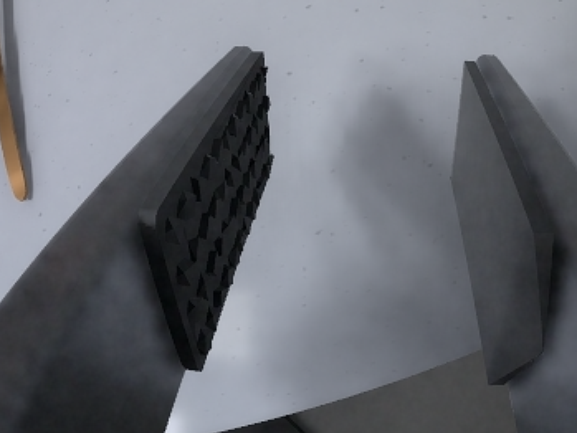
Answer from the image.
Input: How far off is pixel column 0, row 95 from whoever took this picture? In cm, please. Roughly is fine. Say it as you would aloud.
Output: Fourteen centimetres
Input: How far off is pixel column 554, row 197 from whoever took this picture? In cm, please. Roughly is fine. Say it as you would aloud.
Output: Four centimetres
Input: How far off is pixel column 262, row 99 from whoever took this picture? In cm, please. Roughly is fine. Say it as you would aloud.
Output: Nine centimetres
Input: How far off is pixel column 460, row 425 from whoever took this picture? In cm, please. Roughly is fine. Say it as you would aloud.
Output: Eighty-seven centimetres
